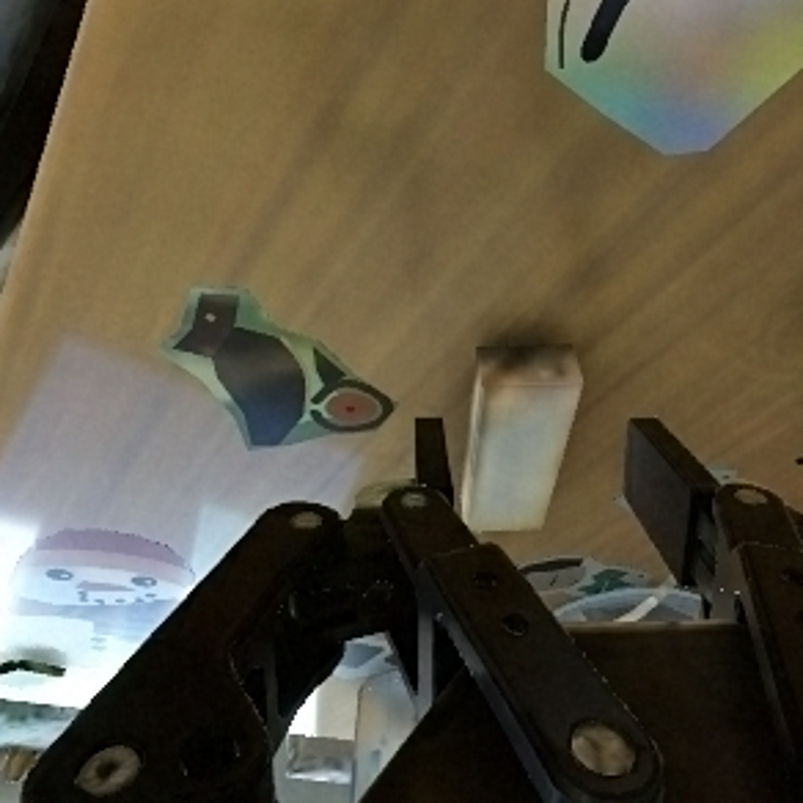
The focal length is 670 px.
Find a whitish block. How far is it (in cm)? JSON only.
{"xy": [507, 457], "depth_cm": 19.1}
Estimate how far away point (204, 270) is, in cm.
15.7
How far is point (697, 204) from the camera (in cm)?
15.0
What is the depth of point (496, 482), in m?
0.20
